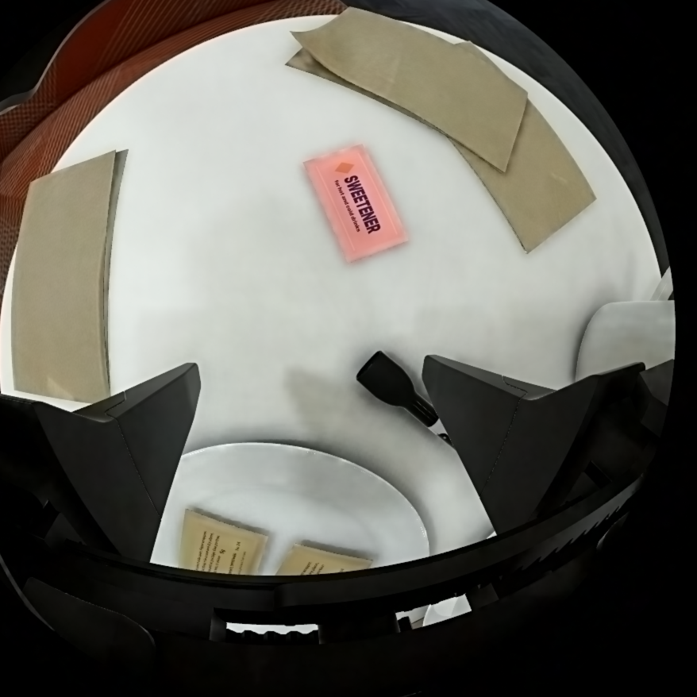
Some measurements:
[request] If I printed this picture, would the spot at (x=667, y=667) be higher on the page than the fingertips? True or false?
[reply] false
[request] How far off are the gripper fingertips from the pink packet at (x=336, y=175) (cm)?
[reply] 10.6
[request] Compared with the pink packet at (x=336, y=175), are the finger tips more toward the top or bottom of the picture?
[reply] bottom
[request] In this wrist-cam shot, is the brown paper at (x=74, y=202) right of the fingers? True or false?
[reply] false
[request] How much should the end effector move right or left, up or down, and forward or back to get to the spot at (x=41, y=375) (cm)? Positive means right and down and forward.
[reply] (-18.4, 3.0, 4.4)
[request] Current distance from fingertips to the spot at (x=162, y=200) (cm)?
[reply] 13.3
